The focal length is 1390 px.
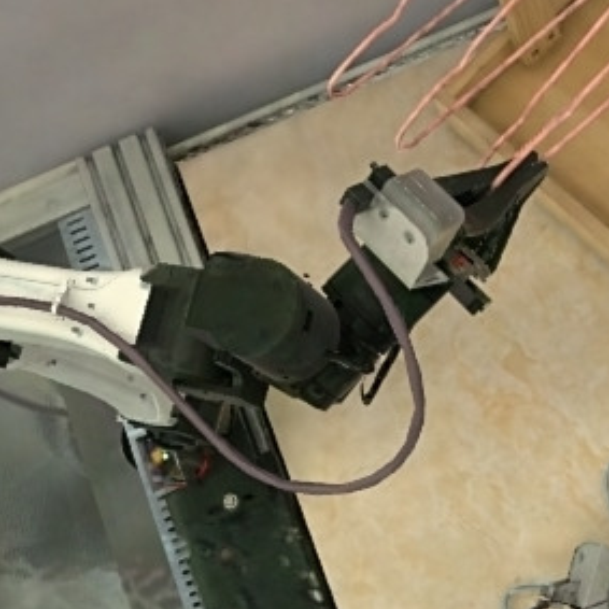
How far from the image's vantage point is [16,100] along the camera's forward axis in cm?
133.6

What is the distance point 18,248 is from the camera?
1.507 m

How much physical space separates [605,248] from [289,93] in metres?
0.412

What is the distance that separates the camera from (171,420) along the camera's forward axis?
46.80 inches

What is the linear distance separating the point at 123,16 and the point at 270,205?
252 millimetres

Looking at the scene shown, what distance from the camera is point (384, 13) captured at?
141.9 centimetres

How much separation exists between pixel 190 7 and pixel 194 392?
0.531 metres

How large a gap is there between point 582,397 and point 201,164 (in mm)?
457

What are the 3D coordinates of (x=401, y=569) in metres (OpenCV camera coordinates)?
(0.090, 0.247, 1.295)

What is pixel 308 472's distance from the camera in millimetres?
1338

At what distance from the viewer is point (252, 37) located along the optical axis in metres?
1.376

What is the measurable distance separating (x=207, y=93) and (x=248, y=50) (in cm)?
7.7

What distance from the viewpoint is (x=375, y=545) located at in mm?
1306

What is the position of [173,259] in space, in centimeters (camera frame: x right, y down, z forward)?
(-13.2, -4.6, 142.6)

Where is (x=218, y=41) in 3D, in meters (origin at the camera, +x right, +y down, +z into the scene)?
(-0.083, -0.254, 1.362)

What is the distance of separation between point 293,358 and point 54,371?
1.211ft

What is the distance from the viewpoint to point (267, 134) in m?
1.436

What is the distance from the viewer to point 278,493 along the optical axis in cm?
134.0
